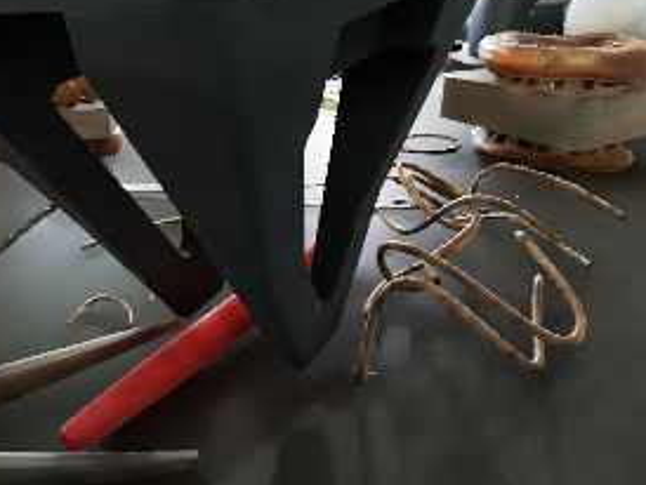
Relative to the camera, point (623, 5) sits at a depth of 10.0 in.
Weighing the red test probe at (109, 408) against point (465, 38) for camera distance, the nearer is the red test probe at (109, 408).
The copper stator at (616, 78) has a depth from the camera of 8.5 in.
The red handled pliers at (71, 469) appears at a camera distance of 3.1 in.
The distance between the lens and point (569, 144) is 8.4 in.
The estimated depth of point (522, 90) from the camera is 8.9 in.
